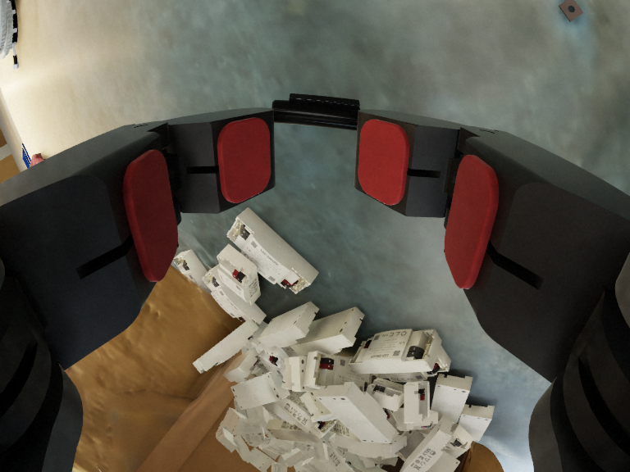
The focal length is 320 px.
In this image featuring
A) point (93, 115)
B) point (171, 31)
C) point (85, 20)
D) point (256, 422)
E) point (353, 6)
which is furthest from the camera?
point (256, 422)

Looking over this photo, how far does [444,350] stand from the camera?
27.8 centimetres

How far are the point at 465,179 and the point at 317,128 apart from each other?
0.150m

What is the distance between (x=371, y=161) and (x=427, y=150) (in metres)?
0.028

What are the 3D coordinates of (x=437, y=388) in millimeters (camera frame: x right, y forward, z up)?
(126, 282, -156)

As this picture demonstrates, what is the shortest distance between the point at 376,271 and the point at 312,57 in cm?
17.5

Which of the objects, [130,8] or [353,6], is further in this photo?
[130,8]

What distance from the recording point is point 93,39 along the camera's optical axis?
26.0 centimetres

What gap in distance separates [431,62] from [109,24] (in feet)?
1.074

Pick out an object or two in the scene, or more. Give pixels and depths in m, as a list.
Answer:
- white component (434, 442): 0.277 m
- black cylinder (302, 113): 0.145 m

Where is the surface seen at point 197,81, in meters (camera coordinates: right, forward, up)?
(-0.100, 0.233, 0.131)

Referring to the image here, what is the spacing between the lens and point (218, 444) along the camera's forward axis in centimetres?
63.1

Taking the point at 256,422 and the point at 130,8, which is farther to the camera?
the point at 256,422

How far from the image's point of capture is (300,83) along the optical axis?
0.641ft

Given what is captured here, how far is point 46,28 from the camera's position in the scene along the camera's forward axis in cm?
29.1

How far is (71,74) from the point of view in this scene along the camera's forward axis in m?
0.320

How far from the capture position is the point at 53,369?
0.045 meters

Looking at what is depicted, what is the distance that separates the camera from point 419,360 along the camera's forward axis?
0.246 meters
